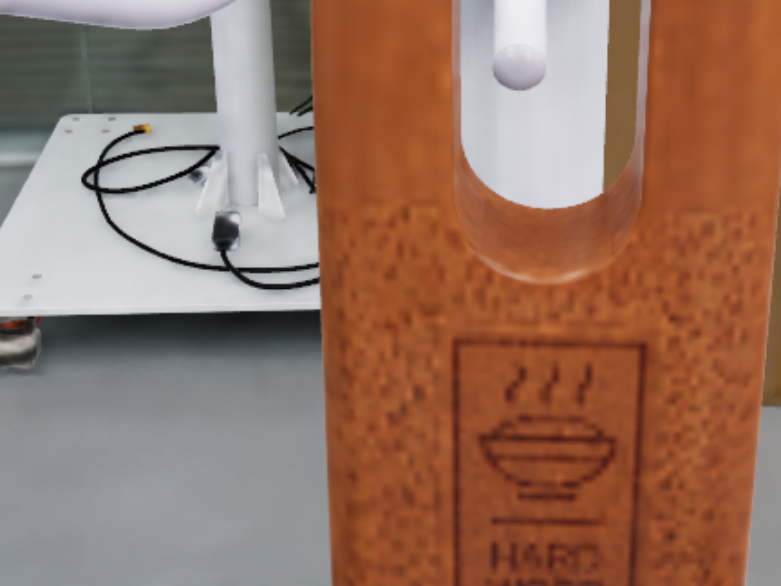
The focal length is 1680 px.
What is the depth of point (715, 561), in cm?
9.8
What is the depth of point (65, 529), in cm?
184.4
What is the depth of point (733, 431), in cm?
9.5
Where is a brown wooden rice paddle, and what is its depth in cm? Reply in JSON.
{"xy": [478, 460], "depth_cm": 9.5}
